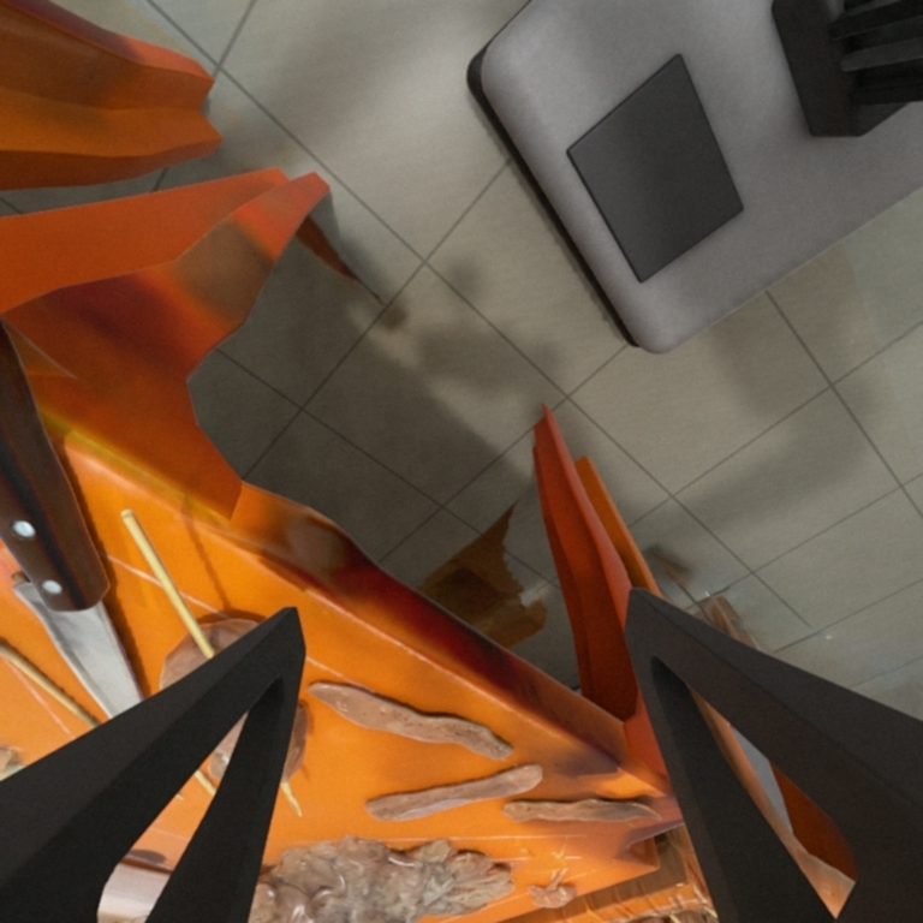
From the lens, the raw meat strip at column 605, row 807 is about thirty-five centimetres away.
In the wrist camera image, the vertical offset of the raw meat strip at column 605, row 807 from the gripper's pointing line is thirty centimetres down.
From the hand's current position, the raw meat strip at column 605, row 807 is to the right.
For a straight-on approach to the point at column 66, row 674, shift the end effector twenty-one centimetres to the left and thirteen centimetres down.
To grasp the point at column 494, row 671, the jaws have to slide right.
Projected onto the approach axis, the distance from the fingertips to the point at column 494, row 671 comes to twelve centimetres.
